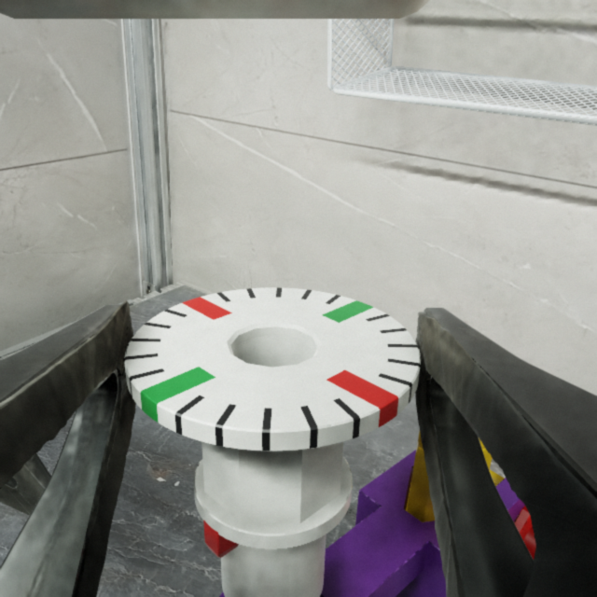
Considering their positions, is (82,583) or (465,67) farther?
(465,67)

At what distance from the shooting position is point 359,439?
0.528 metres

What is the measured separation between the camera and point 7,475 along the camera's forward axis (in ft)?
0.226

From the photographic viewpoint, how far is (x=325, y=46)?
0.602 metres

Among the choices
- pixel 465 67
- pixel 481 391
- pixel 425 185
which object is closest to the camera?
pixel 481 391

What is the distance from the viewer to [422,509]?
17.5cm

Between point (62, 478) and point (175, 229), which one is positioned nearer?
point (62, 478)

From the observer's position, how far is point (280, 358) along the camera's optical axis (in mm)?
125

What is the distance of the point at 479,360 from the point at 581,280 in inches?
19.42

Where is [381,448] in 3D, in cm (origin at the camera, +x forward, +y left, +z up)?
(51.9, -7.3, -13.2)

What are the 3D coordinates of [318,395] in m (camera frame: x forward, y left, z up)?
(0.098, -0.003, -0.016)

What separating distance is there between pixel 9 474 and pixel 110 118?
2.454ft

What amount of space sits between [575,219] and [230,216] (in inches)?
16.32

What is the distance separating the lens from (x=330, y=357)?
0.359ft

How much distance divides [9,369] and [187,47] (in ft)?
2.350

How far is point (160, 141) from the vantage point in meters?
0.779

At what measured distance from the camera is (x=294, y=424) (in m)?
0.090
